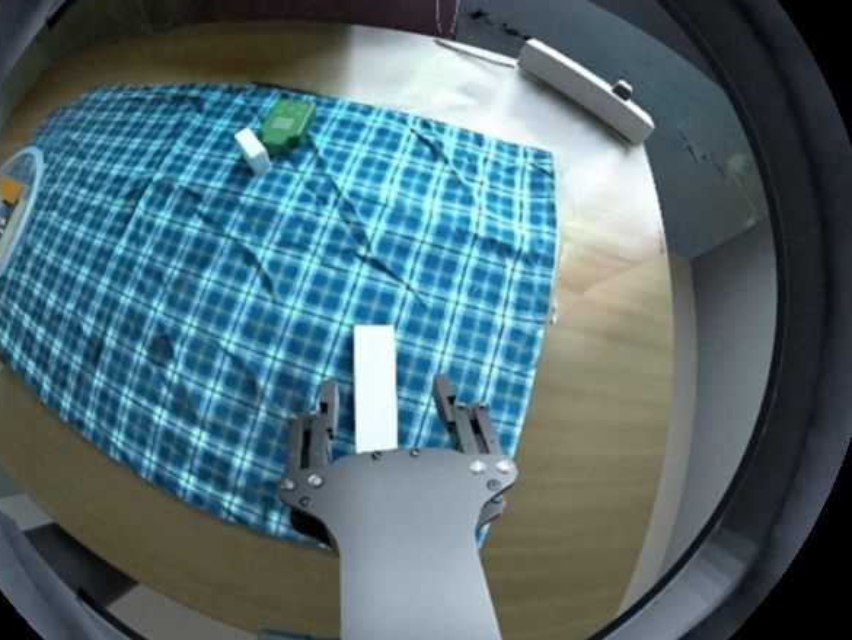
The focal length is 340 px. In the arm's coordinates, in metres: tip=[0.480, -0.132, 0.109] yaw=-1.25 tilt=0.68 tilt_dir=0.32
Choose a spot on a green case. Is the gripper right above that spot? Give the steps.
Green case: at (292, 124)
Going straight down, the gripper lands at: (382, 391)
Gap right in the image ≈ -0.076 m
Gap up in the image ≈ 0.230 m
Image right, in the arm's axes = (cos(yaw), sin(yaw)) = (cos(-1.25), sin(-1.25)) = (0.315, -0.949)
Image up, in the arm's axes = (-sin(yaw), cos(yaw)) = (0.949, 0.315)
Move = gap right · image right + gap up · image up = -0.076 · (0.315, -0.949) + 0.230 · (0.949, 0.315) = (0.194, 0.145) m
Goal = tip + move = (0.480, -0.132) + (0.194, 0.145) = (0.674, 0.013) m
Length of the move = √(0.194² + 0.145²) = 0.242 m
Lined up (within 0.02 m)? 0.242 ≥ 0.02, so no
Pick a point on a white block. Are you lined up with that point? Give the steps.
White block: at (369, 369)
Going straight down, the gripper lands at: (382, 391)
Gap right in the image ≈ -0.009 m
Gap up in the image ≈ 0.015 m
Image right, in the arm's axes = (cos(yaw), sin(yaw)) = (cos(-1.25), sin(-1.25)) = (0.315, -0.949)
Image up, in the arm's axes = (-sin(yaw), cos(yaw)) = (0.949, 0.315)
Move = gap right · image right + gap up · image up = -0.009 · (0.315, -0.949) + 0.015 · (0.949, 0.315) = (0.011, 0.013) m
Goal = tip + move = (0.480, -0.132) + (0.011, 0.013) = (0.491, -0.119) m
Length of the move = √(0.011² + 0.013²) = 0.017 m
Lined up (within 0.02 m)? 0.017 < 0.02, so yes
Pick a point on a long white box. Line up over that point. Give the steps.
Long white box: at (612, 112)
Going straight down, the gripper lands at: (382, 391)
Gap right in the image ≈ 0.302 m
Gap up in the image ≈ 0.299 m
Image right, in the arm's axes = (cos(yaw), sin(yaw)) = (cos(-1.25), sin(-1.25)) = (0.315, -0.949)
Image up, in the arm's axes = (-sin(yaw), cos(yaw)) = (0.949, 0.315)
Move = gap right · image right + gap up · image up = 0.302 · (0.315, -0.949) + 0.299 · (0.949, 0.315) = (0.379, -0.192) m
Goal = tip + move = (0.480, -0.132) + (0.379, -0.192) = (0.859, -0.324) m
Length of the move = √(0.379² + (-0.192)²) = 0.425 m
Lined up already (within 0.02 m)? 0.425 ≥ 0.02, so no
